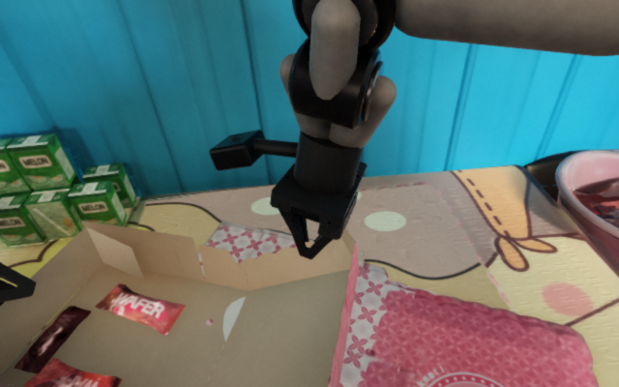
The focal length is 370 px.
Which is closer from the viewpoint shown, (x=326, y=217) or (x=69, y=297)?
(x=326, y=217)

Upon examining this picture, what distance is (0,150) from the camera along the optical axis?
1.566 feet

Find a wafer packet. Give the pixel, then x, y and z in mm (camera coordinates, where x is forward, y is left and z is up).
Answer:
(147, 309), at (423, 186, -133)

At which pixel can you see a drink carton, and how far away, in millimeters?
[37,151], 487 millimeters

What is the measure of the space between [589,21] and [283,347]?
1.076 ft

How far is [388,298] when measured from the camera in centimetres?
44.5

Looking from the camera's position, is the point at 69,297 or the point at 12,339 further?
the point at 69,297

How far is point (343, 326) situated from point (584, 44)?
0.804 feet

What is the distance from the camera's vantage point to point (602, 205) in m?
0.62

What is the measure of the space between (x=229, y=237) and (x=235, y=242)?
1.4 cm

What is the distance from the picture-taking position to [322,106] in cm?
25.0

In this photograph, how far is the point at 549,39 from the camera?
7.32 inches

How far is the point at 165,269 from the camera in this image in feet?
1.55

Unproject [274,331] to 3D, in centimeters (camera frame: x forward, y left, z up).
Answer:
(37.6, 3.6, -14.0)

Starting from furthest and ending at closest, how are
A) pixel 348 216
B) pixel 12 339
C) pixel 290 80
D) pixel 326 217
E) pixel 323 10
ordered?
1. pixel 12 339
2. pixel 348 216
3. pixel 326 217
4. pixel 290 80
5. pixel 323 10

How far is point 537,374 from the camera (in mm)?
370

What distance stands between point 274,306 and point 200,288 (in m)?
0.11

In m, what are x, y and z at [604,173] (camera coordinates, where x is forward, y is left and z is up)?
(0.641, -0.514, 0.034)

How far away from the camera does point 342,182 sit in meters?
0.32
